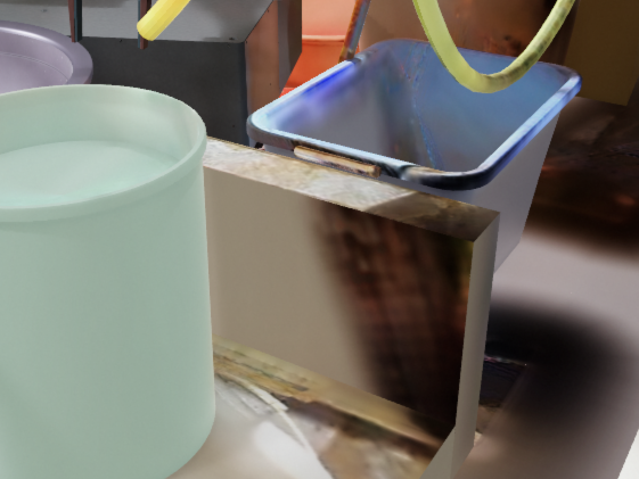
Question: How far does the pale green bucket at (x=64, y=261) lie from the point of view of this shot (inches)?
Answer: 31.0 inches

Question: Distance of the yellow-green hose at (x=442, y=38) from the lens (inches)?
Answer: 31.7 inches

Question: Camera-to-surface at (x=80, y=140) range (inches)?
Answer: 40.4 inches

Question: I want to know how far the surface at (x=79, y=381) is from the camera. Measure in inches.
Answer: 33.8 inches

Question: Let me know the depth of the surface at (x=79, y=298). Measure in inches.
Answer: 31.9 inches

Question: Tell me how far into the scene the surface at (x=508, y=236) sits, measured from the camera. Measure in inches.
Answer: 58.7 inches

Question: The surface at (x=44, y=176) or the surface at (x=312, y=159): which one is farther away from the camera?
Answer: the surface at (x=312, y=159)

